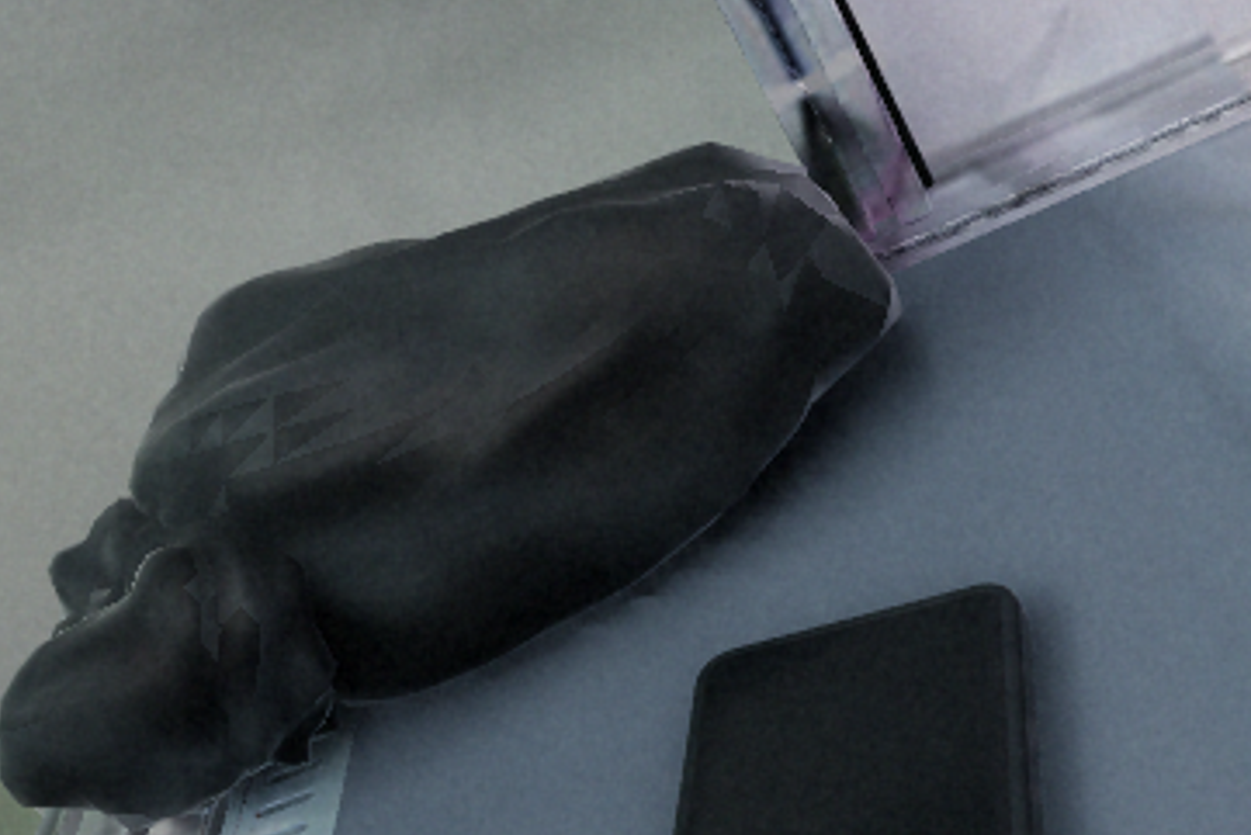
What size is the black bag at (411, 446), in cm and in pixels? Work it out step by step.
Physical size ≈ 23.7 cm
Endpoints: (31, 651), (841, 217)
Size in the image = √((841 - 31)² + (651 - 217)²) = 919 px
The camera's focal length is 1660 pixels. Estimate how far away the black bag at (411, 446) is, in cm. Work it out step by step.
Depth = focal length × physical size / size in the image = 1660 × 23.7 / 919 = 42.8 cm
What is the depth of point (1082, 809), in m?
0.318
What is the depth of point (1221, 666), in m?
0.327
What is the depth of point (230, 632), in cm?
41.5
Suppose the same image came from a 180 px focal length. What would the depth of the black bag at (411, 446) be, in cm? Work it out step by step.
Depth = focal length × physical size / size in the image = 180 × 23.7 / 919 = 4.6 cm
